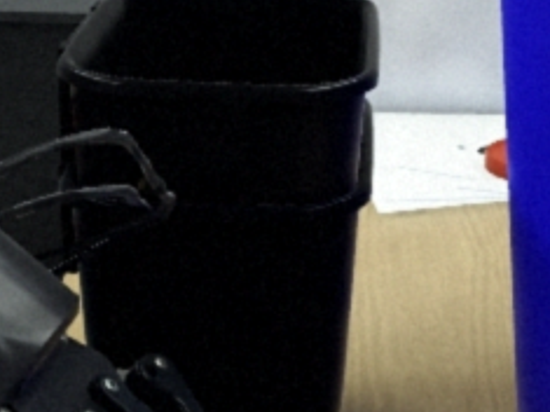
Let me know the depth of the spot at (303, 209).
Options: 617 millimetres | 1106 millimetres | 192 millimetres | 344 millimetres
617 millimetres
Estimate depth: the spot at (490, 3).
Options: 923 millimetres | 1309 millimetres
1309 millimetres
Which one is more in the foreground, the spot at (242, 223) or the spot at (307, 59)?
Options: the spot at (242, 223) | the spot at (307, 59)
the spot at (242, 223)
